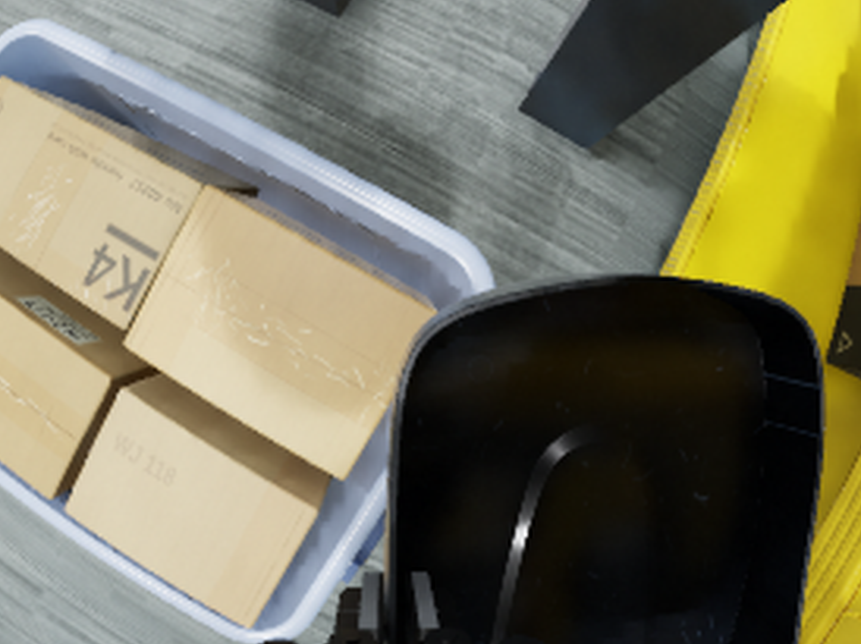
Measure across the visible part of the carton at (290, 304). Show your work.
Actual size ≈ 17.6 cm
Opposite edges: (228, 414), (329, 239)
Apparent size = √((329 - 228)² + (414 - 239)²) = 202 px
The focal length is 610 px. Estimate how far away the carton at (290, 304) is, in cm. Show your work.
Distance from the camera = focal length · actual size / apparent size = 610 · 17.6 / 202 = 53.1 cm
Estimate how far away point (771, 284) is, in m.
0.784
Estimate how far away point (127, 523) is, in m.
0.514
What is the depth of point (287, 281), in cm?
51.0
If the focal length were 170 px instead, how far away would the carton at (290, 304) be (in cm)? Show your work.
Distance from the camera = focal length · actual size / apparent size = 170 · 17.6 / 202 = 14.8 cm
